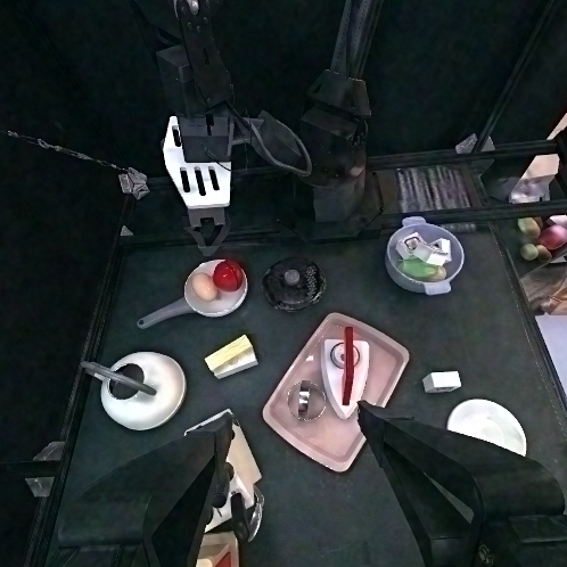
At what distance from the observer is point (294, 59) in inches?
23.43

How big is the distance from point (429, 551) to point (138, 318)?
0.552 m

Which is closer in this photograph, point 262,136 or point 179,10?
point 179,10

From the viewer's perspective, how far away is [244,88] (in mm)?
617

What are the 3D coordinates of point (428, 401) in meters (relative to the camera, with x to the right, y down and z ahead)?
(0.219, 0.187, 0.387)

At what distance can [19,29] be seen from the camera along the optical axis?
506 millimetres

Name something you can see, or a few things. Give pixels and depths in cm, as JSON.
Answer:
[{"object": "dark round kitchenware", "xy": [293, 273], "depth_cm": 51.1}, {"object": "white kettle", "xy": [153, 389], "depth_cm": 36.0}, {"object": "round container", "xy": [413, 222], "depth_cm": 51.5}]

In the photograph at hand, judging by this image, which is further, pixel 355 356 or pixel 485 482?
pixel 355 356

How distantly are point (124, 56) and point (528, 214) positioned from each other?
2.470ft

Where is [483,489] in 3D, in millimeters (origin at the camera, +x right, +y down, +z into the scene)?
(47, 50, 56)

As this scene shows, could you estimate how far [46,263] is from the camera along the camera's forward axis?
46.1 centimetres

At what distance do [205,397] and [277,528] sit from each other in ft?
0.701

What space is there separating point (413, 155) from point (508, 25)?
0.664ft

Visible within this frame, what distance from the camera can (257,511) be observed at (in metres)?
0.261

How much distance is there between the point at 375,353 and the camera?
43.7cm

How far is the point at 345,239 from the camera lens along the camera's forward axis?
53.5 cm

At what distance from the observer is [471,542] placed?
0.056m

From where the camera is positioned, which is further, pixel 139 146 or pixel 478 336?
pixel 139 146
